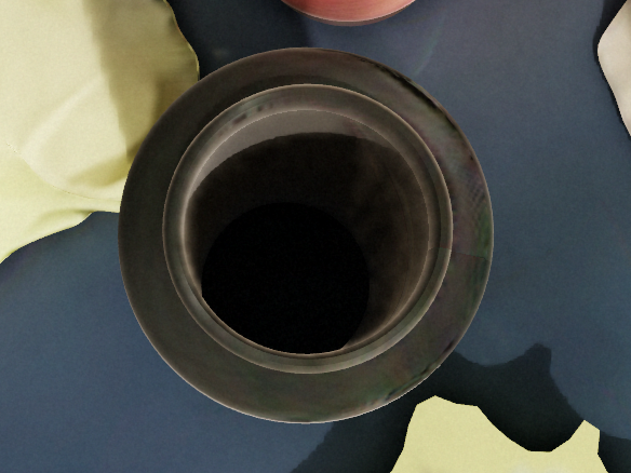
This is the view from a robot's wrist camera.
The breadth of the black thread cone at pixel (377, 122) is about 1.8 inches.
